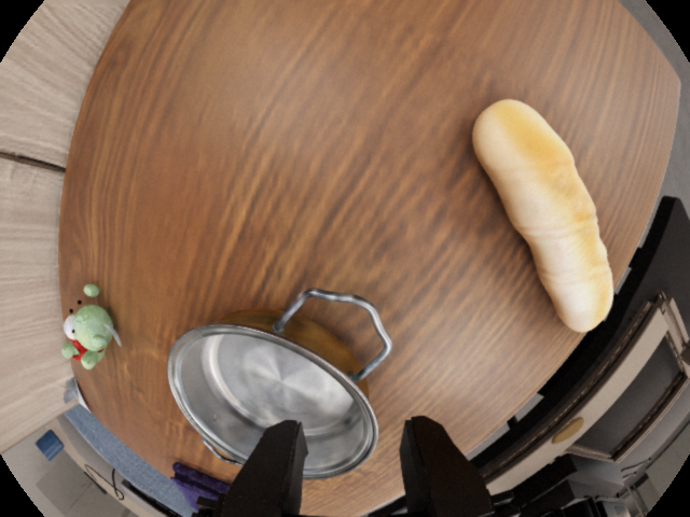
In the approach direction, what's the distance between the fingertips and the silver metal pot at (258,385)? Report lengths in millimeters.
39
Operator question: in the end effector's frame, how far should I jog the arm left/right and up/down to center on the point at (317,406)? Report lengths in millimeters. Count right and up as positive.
(-17, -19)
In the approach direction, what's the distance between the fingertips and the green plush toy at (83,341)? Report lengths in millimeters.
27
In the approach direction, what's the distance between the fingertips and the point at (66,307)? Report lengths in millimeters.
69
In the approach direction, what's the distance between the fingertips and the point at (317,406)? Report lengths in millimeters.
35
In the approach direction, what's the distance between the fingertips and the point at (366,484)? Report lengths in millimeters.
30
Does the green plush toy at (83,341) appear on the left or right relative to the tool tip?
left
